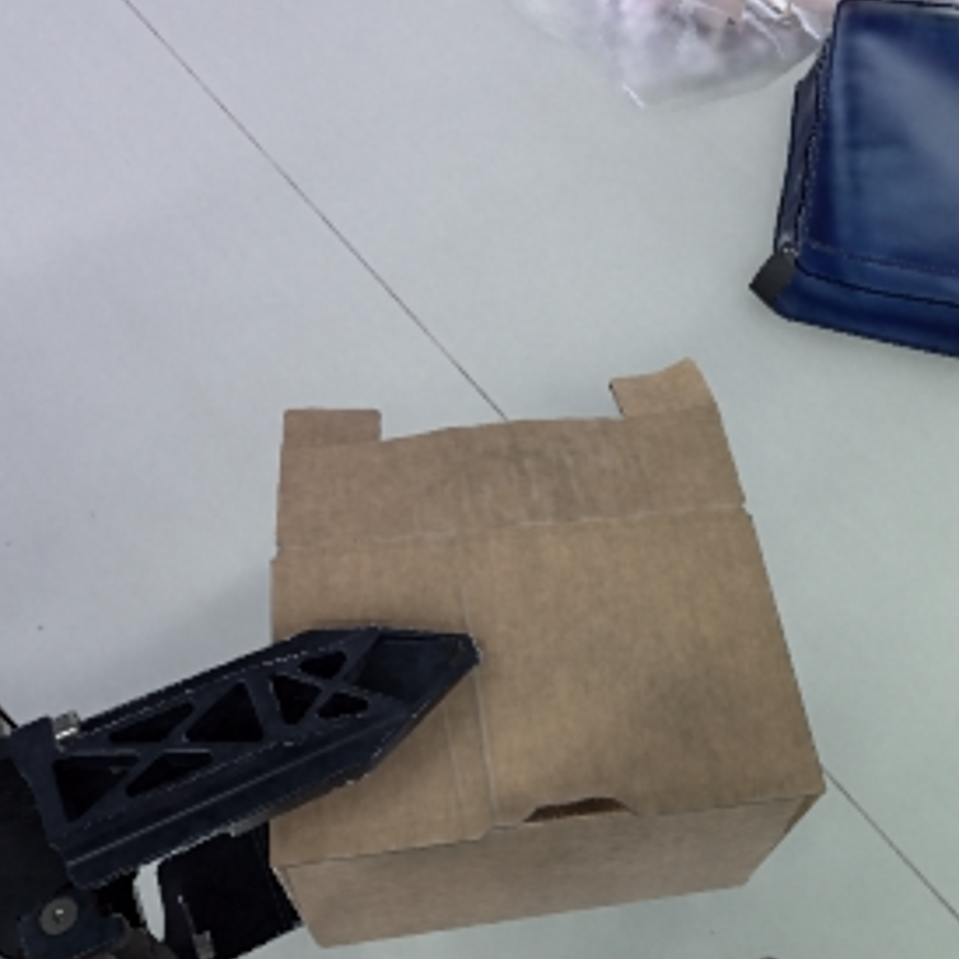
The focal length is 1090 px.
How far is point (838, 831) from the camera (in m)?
0.364
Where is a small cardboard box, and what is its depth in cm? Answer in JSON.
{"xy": [621, 593], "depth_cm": 22.6}
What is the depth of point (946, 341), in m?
0.469
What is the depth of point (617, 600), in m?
0.225
